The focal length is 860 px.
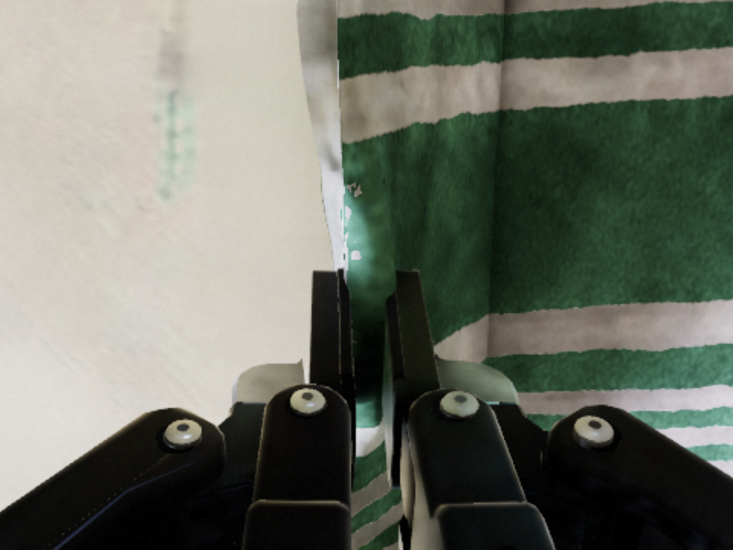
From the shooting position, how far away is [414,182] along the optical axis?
188 mm

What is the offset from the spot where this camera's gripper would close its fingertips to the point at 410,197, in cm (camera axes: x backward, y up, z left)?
(-2.1, 2.4, -1.0)

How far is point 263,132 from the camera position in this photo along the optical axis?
0.762ft

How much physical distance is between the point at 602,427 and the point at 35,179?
0.586 ft

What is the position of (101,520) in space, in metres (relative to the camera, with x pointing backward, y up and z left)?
(-0.098, -0.029, 0.031)

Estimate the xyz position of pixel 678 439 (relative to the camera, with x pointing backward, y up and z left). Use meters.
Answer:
(-0.251, -0.047, -0.090)

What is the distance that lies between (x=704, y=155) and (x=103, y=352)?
0.176 metres

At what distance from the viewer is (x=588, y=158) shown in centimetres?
23.0

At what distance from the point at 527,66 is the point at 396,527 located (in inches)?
4.76

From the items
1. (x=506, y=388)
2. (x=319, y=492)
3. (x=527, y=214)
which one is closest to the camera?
(x=319, y=492)

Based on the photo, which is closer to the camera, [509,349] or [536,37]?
[536,37]

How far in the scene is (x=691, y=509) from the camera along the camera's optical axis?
0.103 metres

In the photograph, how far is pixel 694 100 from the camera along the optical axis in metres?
0.227

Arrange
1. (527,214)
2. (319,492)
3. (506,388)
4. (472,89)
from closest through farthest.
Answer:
(319,492) < (506,388) < (472,89) < (527,214)

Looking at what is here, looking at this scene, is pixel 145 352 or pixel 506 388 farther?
pixel 145 352

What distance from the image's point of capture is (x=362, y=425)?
16.0 cm

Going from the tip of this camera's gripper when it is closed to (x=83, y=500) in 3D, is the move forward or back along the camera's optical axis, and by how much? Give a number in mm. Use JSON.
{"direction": "back", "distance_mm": 63}

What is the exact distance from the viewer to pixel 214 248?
24.0cm

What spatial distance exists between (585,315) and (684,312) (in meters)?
0.027

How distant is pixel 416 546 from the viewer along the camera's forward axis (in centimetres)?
11.3

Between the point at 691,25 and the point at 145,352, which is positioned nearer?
the point at 691,25

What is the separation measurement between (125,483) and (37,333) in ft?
0.517

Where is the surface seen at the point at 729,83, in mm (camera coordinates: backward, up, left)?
(-227, 50, -94)

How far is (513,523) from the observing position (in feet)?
0.313

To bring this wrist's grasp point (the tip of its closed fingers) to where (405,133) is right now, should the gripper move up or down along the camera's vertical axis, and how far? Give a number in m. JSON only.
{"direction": "up", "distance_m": 0.037}

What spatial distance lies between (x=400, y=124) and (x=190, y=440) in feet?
0.302

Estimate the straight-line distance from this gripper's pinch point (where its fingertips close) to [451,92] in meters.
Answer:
0.067
